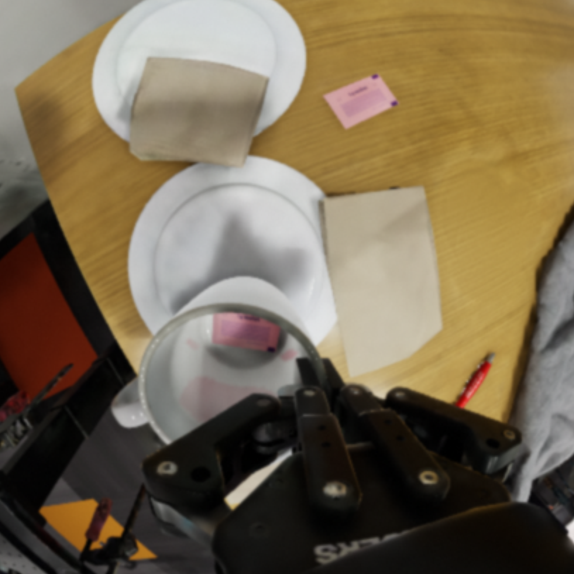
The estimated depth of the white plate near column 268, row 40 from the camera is 21 cm.
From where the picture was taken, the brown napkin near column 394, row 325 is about 28 cm away.
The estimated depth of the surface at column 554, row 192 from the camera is 28 cm.
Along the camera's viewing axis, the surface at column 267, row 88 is 23 cm out.
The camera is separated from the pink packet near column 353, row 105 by 24 cm.
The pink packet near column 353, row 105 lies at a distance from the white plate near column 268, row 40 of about 9 cm.
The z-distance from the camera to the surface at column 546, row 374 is 28 cm.
